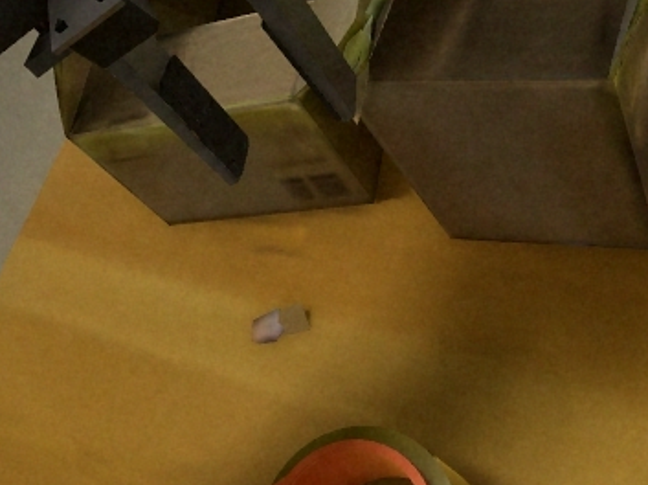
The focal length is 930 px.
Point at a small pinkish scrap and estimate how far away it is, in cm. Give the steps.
Pixel: (290, 322)
Endpoints: (251, 333), (304, 315)
Apparent size = sqrt((304 - 251)**2 + (333 - 315)**2) = 56 px
Actual size ~ 3.4 cm
Distance = focal length * actual size / apparent size = 930 * 3.4 / 56 = 56.5 cm
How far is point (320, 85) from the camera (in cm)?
30.3
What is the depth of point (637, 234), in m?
0.425
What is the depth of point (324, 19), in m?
0.446
